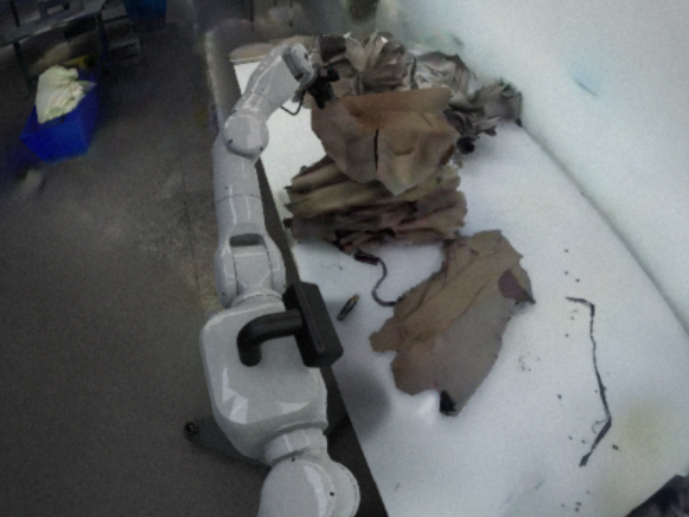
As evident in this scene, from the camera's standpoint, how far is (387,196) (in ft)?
3.860

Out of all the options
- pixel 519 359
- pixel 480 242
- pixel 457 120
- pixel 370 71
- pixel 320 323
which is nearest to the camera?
pixel 320 323

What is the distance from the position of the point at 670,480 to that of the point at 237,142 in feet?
4.630

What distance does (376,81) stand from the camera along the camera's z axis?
1886mm

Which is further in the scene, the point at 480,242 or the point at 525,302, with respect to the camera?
the point at 480,242

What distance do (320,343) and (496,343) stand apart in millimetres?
720

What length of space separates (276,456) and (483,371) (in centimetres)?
66.0

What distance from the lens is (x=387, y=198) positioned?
3.867 ft

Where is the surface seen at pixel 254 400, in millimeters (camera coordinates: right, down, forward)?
(-125, 193, 550)

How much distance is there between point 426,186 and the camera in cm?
117.4

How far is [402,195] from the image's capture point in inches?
45.72

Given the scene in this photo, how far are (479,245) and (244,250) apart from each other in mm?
791

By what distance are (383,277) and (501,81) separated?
1.261 m

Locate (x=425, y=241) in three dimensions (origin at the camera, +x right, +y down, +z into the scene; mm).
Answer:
(255, -56, 1332)

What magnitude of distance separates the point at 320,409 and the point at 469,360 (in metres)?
0.581

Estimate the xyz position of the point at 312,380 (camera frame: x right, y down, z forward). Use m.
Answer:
(-0.046, 0.171, 0.582)

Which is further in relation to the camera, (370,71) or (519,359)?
(370,71)

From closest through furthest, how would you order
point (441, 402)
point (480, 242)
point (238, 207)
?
1. point (238, 207)
2. point (441, 402)
3. point (480, 242)

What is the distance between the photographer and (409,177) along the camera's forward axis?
1.117 metres

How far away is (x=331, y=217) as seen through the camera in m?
1.243

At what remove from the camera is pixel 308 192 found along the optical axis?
4.043 feet

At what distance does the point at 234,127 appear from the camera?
2.639 feet

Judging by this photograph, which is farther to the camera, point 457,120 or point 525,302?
point 457,120
